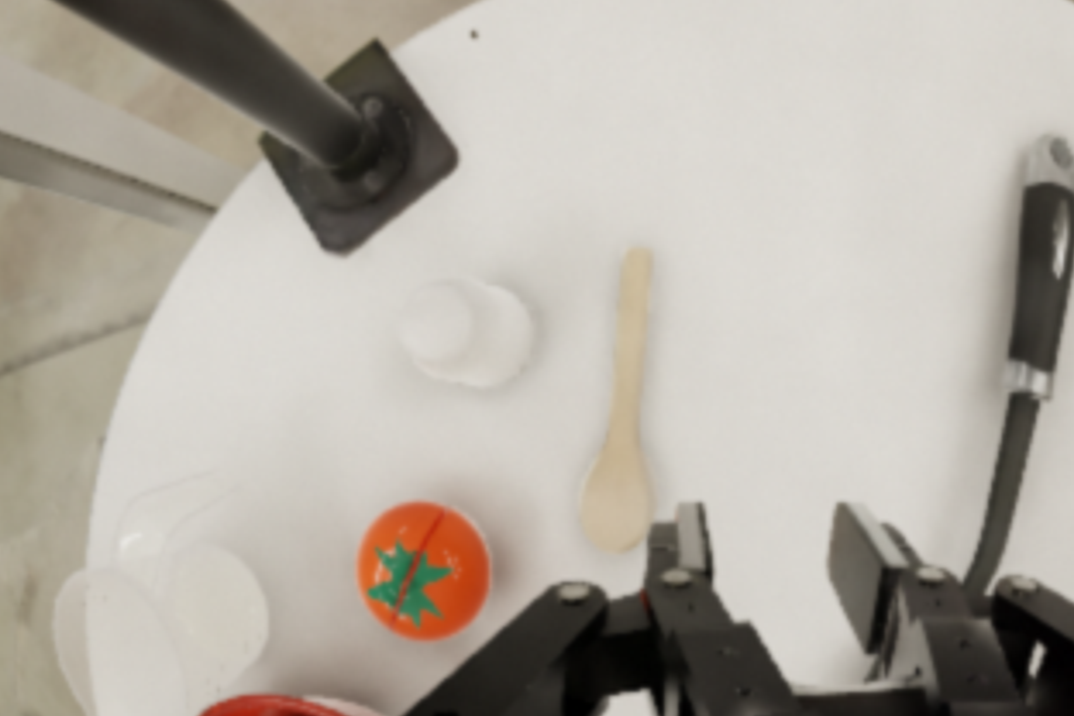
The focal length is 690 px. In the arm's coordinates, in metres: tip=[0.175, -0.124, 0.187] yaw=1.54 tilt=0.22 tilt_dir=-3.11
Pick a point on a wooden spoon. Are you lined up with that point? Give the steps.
Wooden spoon: pixel (617, 521)
Spot straight below the gripper: (719, 473)
Gap right in the picture ≈ -0.043 m
Gap up in the picture ≈ -0.021 m
Picture right, in the arm's axes = (cos(yaw), sin(yaw)) = (cos(1.54), sin(1.54)) = (0.031, 1.000)
Picture up, in the arm's axes = (-sin(yaw), cos(yaw)) = (-1.000, 0.031)
Move = gap right × picture right + gap up × picture up = -0.043 × (0.031, 1.000) + (-0.021) × (-1.000, 0.031) = (0.020, -0.044) m
Goal = tip + move = (0.175, -0.124) + (0.020, -0.044) = (0.195, -0.168) m
Distance to move = √(0.020² + (-0.044)²) = 0.048 m
Lined up (within 0.02 m)? 0.048 ≥ 0.02, so no
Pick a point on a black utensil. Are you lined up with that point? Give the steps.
Black utensil: pixel (1048, 204)
Spot straight below the gripper: (719, 473)
Gap right in the picture ≈ 0.145 m
Gap up in the picture ≈ 0.123 m
Picture right, in the arm's axes = (cos(yaw), sin(yaw)) = (cos(1.54), sin(1.54)) = (0.031, 1.000)
Picture up, in the arm's axes = (-sin(yaw), cos(yaw)) = (-1.000, 0.031)
Move = gap right × picture right + gap up × picture up = 0.145 × (0.031, 1.000) + 0.123 × (-1.000, 0.031) = (-0.119, 0.149) m
Goal = tip + move = (0.175, -0.124) + (-0.119, 0.149) = (0.056, 0.025) m
Distance to move = √((-0.119)² + 0.149²) = 0.191 m
Lined up (within 0.02 m)? 0.191 ≥ 0.02, so no
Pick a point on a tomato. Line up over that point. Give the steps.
Tomato: pixel (373, 576)
Spot straight below the gripper: (719, 473)
Gap right in the picture ≈ -0.137 m
Gap up in the picture ≈ -0.039 m
Picture right, in the arm's axes = (cos(yaw), sin(yaw)) = (cos(1.54), sin(1.54)) = (0.031, 1.000)
Picture up, in the arm's axes = (-sin(yaw), cos(yaw)) = (-1.000, 0.031)
Move = gap right × picture right + gap up × picture up = -0.137 × (0.031, 1.000) + (-0.039) × (-1.000, 0.031) = (0.035, -0.138) m
Goal = tip + move = (0.175, -0.124) + (0.035, -0.138) = (0.210, -0.262) m
Distance to move = √(0.035² + (-0.138)²) = 0.142 m
Lined up to begin with (within 0.02 m)? 0.142 ≥ 0.02, so no
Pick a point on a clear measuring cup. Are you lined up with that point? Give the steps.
Clear measuring cup: pixel (115, 648)
Spot straight below the gripper: (719, 473)
Gap right in the picture ≈ -0.283 m
Gap up in the picture ≈ -0.090 m
Picture right, in the arm's axes = (cos(yaw), sin(yaw)) = (cos(1.54), sin(1.54)) = (0.031, 1.000)
Picture up, in the arm's axes = (-sin(yaw), cos(yaw)) = (-1.000, 0.031)
Move = gap right × picture right + gap up × picture up = -0.283 × (0.031, 1.000) + (-0.090) × (-1.000, 0.031) = (0.081, -0.286) m
Goal = tip + move = (0.175, -0.124) + (0.081, -0.286) = (0.256, -0.410) m
Distance to move = √(0.081² + (-0.286)²) = 0.297 m
Lined up (within 0.02 m)? 0.297 ≥ 0.02, so no
